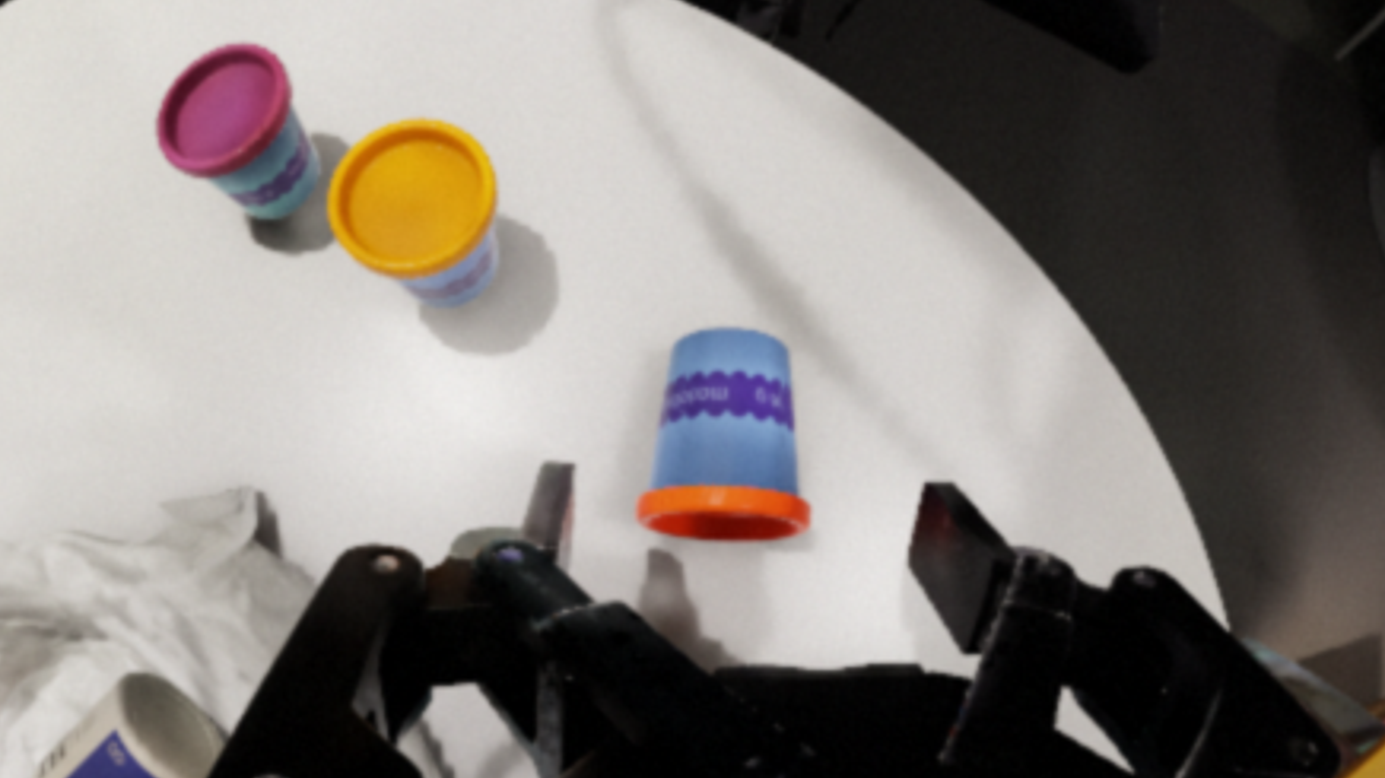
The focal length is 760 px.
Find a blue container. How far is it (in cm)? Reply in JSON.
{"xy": [722, 385], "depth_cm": 21.1}
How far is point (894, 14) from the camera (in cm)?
117.4
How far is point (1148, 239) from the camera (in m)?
1.07
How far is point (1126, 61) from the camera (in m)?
0.28
